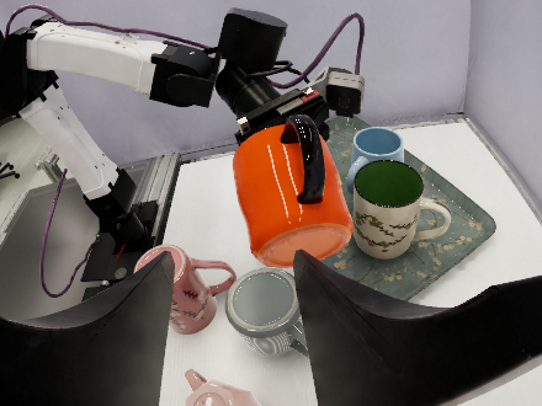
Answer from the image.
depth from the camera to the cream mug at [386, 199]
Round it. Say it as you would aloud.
Fifty-four centimetres
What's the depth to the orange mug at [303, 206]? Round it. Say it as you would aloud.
Twenty-two centimetres
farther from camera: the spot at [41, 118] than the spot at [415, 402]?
Yes
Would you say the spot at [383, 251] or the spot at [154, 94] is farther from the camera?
The spot at [383, 251]
